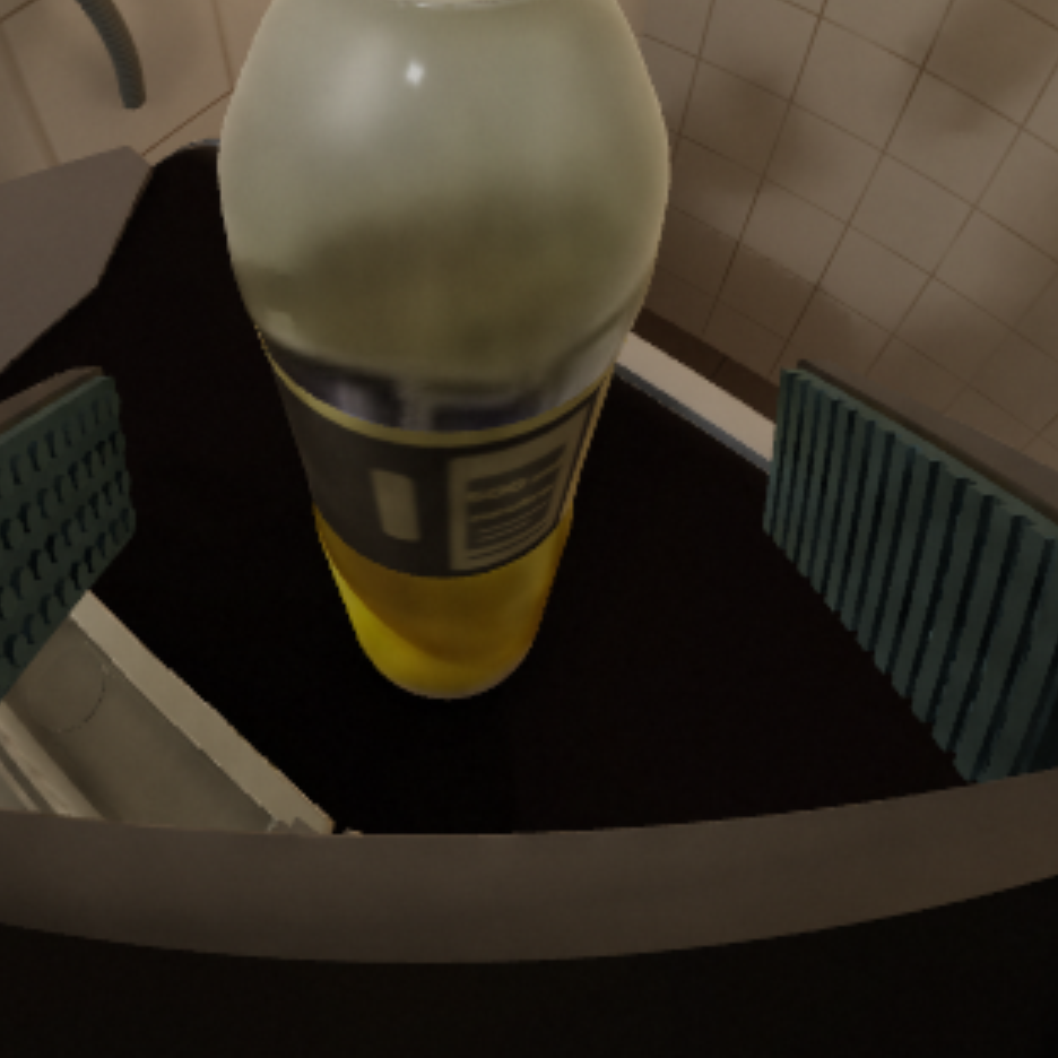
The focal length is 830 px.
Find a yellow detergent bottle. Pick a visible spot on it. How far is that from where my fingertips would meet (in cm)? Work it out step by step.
Where the fingertips would meet: pixel (450, 421), depth ≈ 11.4 cm
Yellow detergent bottle: pixel (469, 215), depth ≈ 7.8 cm
Forward = object depth - fingertip depth = 7.8 - 11.4 = -3.6 cm
Right of the fingertips ≈ 0.2 cm
Down from the fingertips ≈ -1.7 cm
Total distance = √(forward² + right² + down²) = √((-3.6)² + 0.2² + (-1.7)²) = 4.0 cm
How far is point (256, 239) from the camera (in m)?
0.088
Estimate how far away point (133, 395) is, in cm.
30.2
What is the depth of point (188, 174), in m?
0.360
